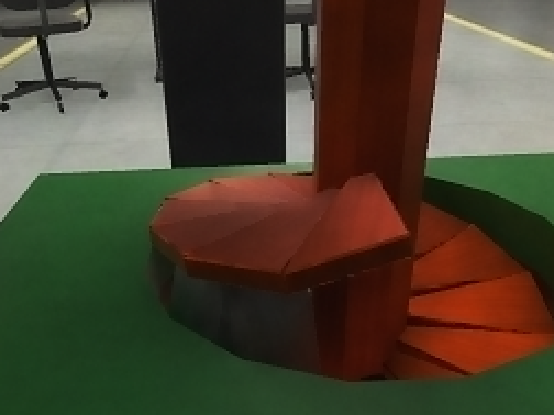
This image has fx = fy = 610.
**Question:** Which would the camera see as farther away: the spot at pixel (183, 23) or the spot at pixel (128, 308)?
**Answer:** My answer is the spot at pixel (183, 23).

**Question:** How far away does the spot at pixel (440, 240) sit from the point where this was shot?
**Answer:** The spot at pixel (440, 240) sits about 11.1 centimeters away.

**Question:** How far is the spot at pixel (1, 288) from where the picture was taken?
**Answer:** Around 8.7 centimeters.

**Question:** Is distance camera to the spot at pixel (234, 205) smaller than 4.4 centimeters? (yes/no)
**Answer:** No.

